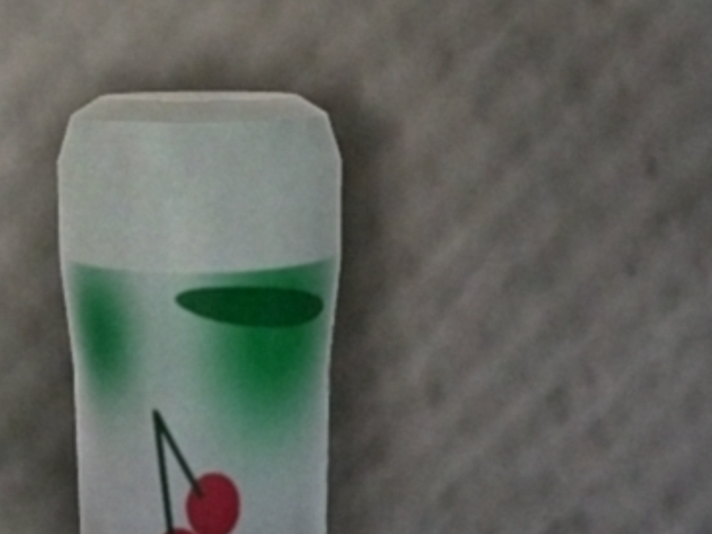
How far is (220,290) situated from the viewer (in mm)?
154

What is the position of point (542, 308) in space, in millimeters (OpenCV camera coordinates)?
(27, 6, 197)

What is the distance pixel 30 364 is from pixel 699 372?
0.098 metres

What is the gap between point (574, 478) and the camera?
20.2cm

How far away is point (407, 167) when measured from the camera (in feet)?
0.627

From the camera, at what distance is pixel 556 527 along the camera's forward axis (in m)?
0.203

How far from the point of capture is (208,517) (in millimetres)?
160

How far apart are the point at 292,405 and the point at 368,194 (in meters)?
0.040

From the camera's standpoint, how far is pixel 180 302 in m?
0.154

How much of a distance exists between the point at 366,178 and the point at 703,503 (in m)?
0.071

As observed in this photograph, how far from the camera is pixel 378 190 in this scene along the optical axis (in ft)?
0.628

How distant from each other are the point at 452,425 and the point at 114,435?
57 mm

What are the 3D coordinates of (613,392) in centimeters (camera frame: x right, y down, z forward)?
(3.8, 1.8, 20.0)

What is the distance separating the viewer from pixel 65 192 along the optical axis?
6.32 inches

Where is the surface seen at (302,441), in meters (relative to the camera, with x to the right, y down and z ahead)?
(-0.007, 0.022, 0.165)

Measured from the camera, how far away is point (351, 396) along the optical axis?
19.6 cm
